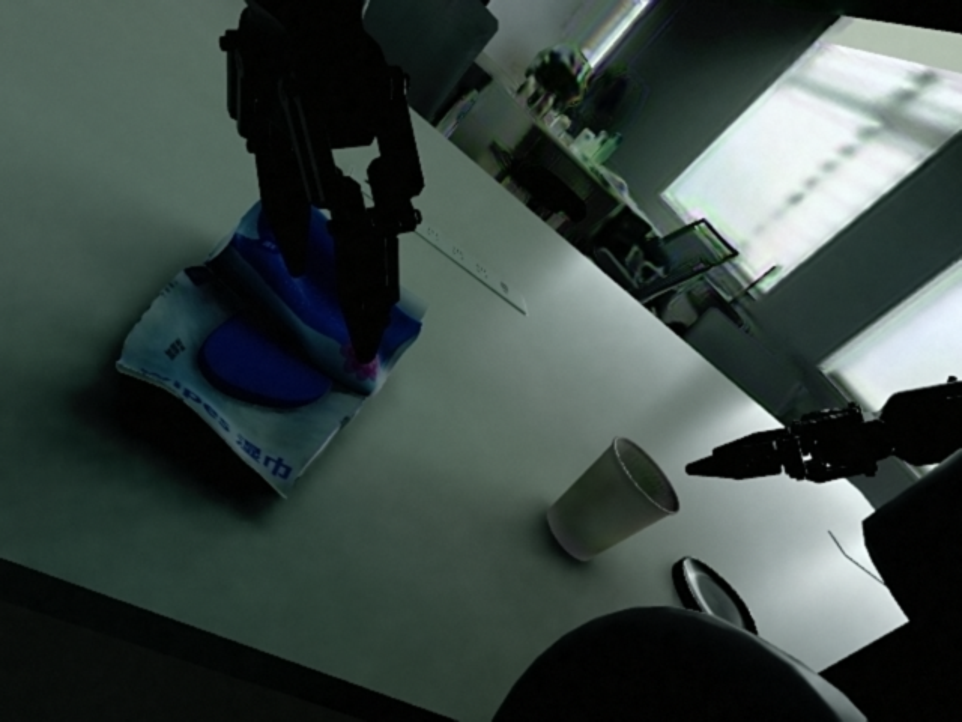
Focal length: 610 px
For my lab report, what is the width of the plain cup at 620,486 (inches)? Tell me briefly.
About 2.4 in.

Find the distance between the power strip at 474,263 and the wet wipes pack at 236,397. I need it in inches. Tell me briefly.
Somewhere around 20.6 in.

As seen in the photo, which lies farther from the camera: the wet wipes pack at 236,397 or the plain cup at 620,486? Tell me briefly.
The plain cup sits farther back.

What's your best estimate of how long the plain cup at 620,486 is (inches)? Tell me briefly.
Roughly 4.1 in at its longest.

What's the camera's distance to the power strip at 474,263 (inches)? Tell me briefly.
Depth: 32.6 in.

